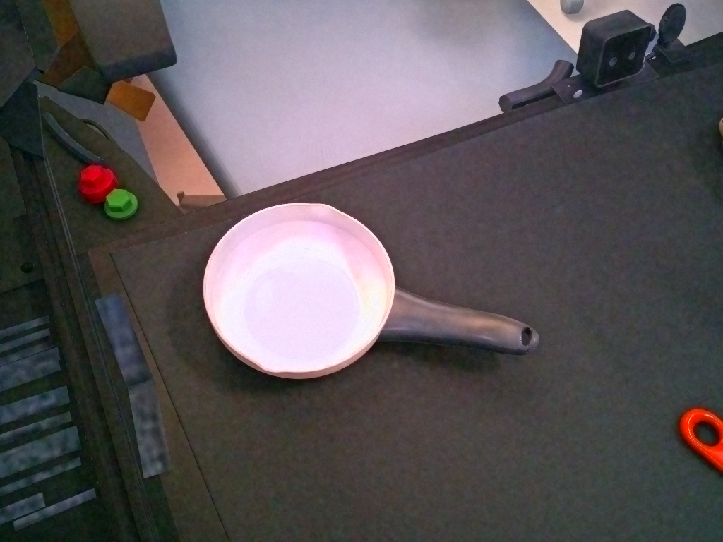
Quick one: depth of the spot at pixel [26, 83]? 54.4 centimeters
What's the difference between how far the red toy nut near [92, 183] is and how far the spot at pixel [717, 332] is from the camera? 16.3 centimeters
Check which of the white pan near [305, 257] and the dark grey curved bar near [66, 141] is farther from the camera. the dark grey curved bar
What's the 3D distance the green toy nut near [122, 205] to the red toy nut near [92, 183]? 3.2 centimeters
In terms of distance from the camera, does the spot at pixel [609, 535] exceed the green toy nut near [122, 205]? no
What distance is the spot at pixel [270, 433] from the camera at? 43.7 centimeters
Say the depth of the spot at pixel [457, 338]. 43.5 centimeters
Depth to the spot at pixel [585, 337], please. 47.1 centimeters
